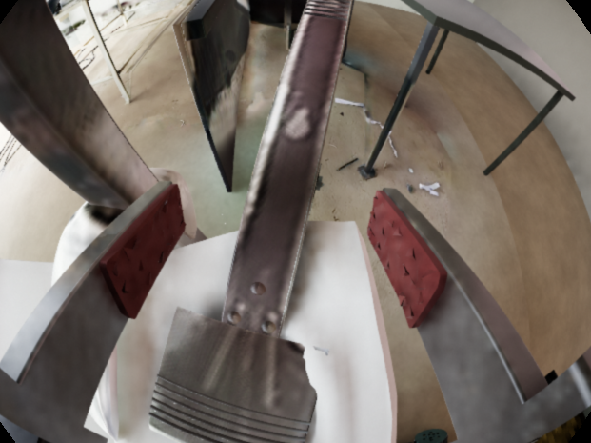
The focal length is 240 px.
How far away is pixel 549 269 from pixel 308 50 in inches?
74.91

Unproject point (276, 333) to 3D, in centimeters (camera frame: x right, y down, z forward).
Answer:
(-0.7, 4.3, 8.6)

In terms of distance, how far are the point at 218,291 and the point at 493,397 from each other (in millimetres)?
99

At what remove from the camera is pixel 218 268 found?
10.0 cm

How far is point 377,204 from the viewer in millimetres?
71

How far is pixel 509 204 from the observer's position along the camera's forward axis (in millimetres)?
1095

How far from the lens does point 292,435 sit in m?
0.07

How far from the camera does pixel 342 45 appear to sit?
92mm

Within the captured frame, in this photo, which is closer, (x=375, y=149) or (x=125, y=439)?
(x=125, y=439)

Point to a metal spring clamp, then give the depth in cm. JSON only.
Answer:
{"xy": [234, 381], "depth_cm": 7.7}

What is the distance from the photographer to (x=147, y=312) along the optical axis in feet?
0.29

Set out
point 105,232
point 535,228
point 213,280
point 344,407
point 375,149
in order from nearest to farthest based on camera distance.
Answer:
point 105,232, point 344,407, point 213,280, point 375,149, point 535,228

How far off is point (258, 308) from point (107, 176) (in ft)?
0.24

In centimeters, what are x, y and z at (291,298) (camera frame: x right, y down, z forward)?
(-0.1, 3.1, 9.5)

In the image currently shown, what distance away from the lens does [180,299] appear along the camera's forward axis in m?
0.09

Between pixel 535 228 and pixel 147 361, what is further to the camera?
pixel 535 228

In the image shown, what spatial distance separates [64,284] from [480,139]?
6.260 feet

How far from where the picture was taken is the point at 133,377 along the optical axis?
0.255ft
